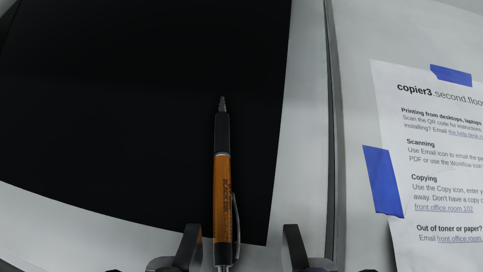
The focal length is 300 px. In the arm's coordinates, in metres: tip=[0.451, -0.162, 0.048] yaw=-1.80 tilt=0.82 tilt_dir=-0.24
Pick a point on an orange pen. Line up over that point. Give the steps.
Orange pen: pixel (224, 200)
Where the gripper would land: (243, 252)
Offset right in the image ~ -0.011 m
Offset up in the image ~ 0.031 m
Image right, in the arm's axes = (cos(yaw), sin(yaw)) = (cos(-1.80), sin(-1.80)) = (-0.227, -0.974)
Image up, in the arm's axes = (-sin(yaw), cos(yaw)) = (0.974, -0.227)
Move = offset right * image right + offset up * image up = -0.011 * (-0.227, -0.974) + 0.031 * (0.974, -0.227) = (0.033, 0.004) m
Target = tip + move = (0.451, -0.162) + (0.033, 0.004) = (0.484, -0.158) m
Distance to move = sqrt(0.033**2 + 0.004**2) = 0.033 m
Lined up to begin with (within 0.02 m)? 0.033 >= 0.02, so no
